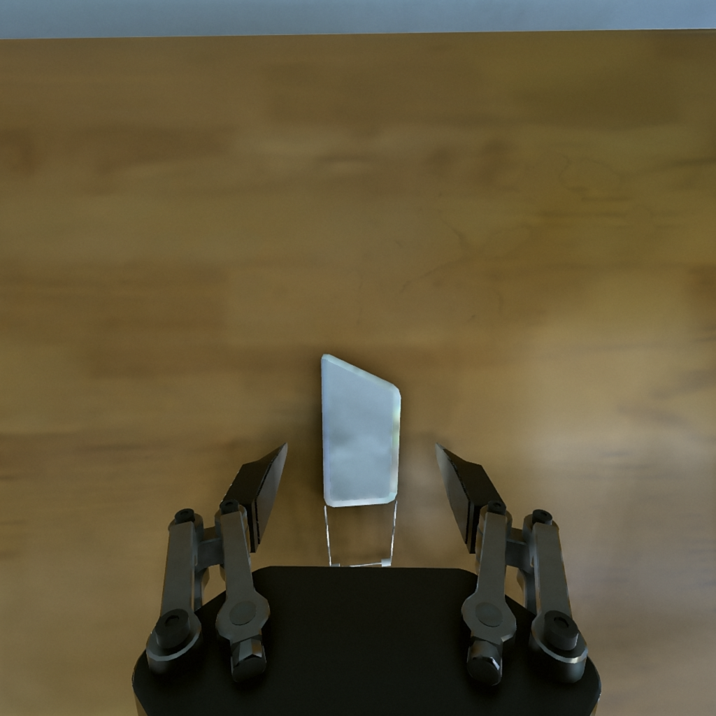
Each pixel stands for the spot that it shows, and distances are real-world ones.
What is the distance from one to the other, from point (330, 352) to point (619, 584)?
19.9 centimetres

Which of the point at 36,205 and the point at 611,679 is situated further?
the point at 36,205

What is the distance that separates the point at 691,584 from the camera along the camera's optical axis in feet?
0.649

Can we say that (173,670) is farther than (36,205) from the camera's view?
No

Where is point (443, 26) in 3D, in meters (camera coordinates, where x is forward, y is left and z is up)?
(0.342, -0.078, 0.303)

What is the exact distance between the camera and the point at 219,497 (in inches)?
8.17

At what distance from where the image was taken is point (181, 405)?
216 millimetres

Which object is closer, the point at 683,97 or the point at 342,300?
the point at 342,300

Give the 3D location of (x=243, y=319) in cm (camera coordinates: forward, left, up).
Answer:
(22.4, 6.8, 2.3)

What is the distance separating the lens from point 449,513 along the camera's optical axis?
8.06 inches

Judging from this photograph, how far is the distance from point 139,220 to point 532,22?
38.0 cm

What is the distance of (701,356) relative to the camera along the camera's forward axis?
0.217 m

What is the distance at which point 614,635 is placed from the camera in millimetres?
194

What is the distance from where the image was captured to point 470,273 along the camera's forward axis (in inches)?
8.96

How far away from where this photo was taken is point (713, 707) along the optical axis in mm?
189

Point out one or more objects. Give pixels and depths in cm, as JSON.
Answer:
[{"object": "slanted flat block", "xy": [351, 401], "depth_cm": 20.0}]

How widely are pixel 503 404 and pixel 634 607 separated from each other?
12.3 centimetres

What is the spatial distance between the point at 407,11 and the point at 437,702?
452mm
